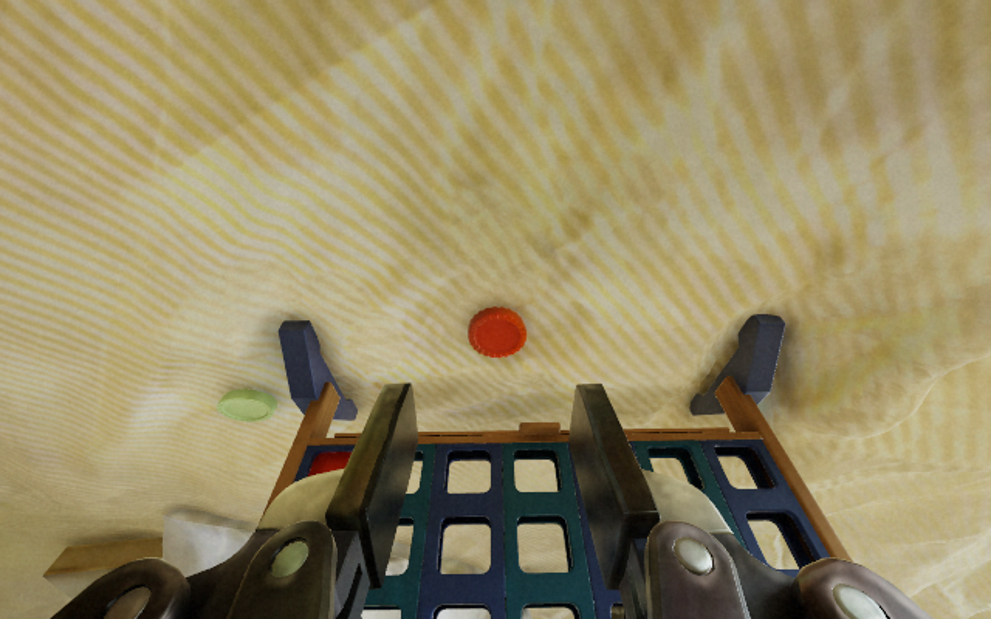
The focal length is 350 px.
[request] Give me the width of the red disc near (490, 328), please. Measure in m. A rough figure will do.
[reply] 0.03m
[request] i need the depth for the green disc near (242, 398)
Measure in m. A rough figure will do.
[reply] 0.21m
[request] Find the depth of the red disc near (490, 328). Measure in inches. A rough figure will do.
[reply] 7in
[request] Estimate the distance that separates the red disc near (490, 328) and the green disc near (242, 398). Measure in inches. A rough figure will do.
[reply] 6in
